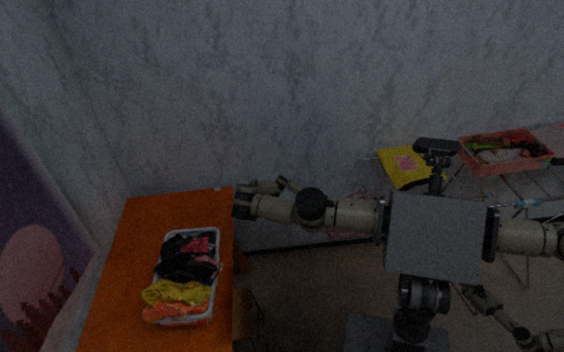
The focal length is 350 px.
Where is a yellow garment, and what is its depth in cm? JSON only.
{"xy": [199, 292], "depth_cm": 130.4}
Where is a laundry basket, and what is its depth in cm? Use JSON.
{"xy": [176, 319], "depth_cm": 127.2}
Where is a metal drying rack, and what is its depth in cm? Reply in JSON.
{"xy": [536, 202], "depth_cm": 162.4}
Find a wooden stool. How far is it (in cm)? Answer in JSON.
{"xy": [243, 294], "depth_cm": 184.1}
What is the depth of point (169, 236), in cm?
159.1
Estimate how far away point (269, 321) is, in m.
2.171
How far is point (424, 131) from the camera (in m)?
1.980
